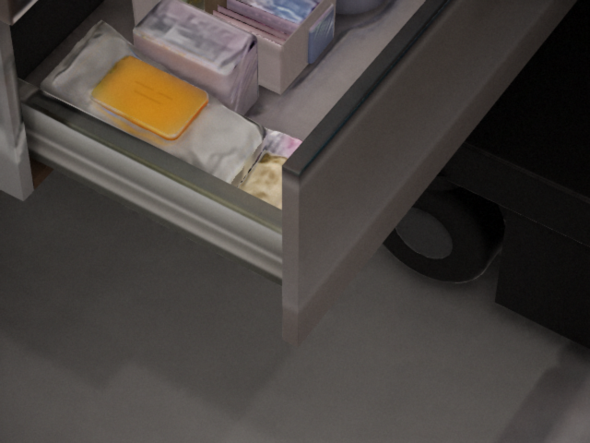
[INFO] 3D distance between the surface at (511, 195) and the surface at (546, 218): 0.05 meters.
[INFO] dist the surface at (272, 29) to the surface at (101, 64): 0.18 meters.
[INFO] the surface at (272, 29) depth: 2.07 meters.
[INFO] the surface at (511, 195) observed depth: 2.30 meters.
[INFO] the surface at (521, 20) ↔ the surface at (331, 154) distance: 0.39 meters.
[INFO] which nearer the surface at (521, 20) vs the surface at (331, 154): The surface at (331, 154).
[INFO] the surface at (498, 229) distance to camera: 2.42 meters.
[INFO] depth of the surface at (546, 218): 2.29 meters.
